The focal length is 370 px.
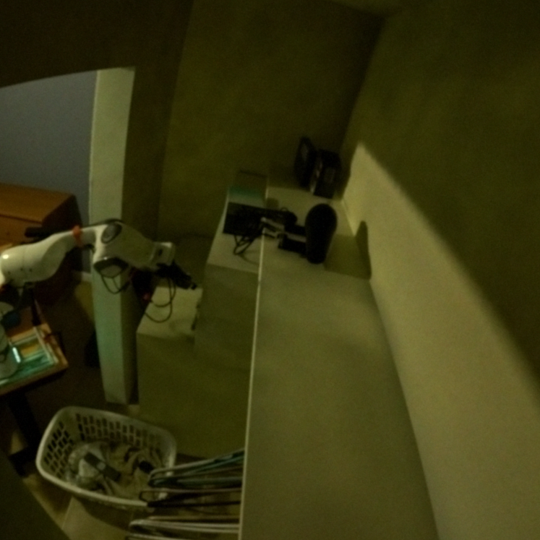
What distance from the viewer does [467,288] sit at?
0.499m

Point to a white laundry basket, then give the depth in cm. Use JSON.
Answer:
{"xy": [67, 419], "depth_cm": 143.9}

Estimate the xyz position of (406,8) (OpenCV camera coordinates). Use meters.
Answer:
(0.446, -0.884, 0.960)

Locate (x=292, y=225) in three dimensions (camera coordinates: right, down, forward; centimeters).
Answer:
(6.3, -12.5, 104.0)

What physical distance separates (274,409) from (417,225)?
0.461 m

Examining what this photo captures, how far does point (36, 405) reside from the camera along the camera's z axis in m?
1.993

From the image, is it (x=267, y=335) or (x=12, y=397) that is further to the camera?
(x=12, y=397)

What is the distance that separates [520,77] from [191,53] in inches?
53.72

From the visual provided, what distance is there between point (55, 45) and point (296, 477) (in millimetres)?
843

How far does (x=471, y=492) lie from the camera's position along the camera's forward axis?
13.98 inches

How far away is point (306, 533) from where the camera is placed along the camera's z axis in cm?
36.6

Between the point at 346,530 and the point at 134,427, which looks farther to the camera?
the point at 134,427

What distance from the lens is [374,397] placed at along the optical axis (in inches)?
23.03

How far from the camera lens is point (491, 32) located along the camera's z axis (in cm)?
50.0

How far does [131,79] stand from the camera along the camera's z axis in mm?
978

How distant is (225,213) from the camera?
3.589 ft

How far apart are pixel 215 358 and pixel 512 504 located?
38.95 inches

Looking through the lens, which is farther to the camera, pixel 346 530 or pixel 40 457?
pixel 40 457
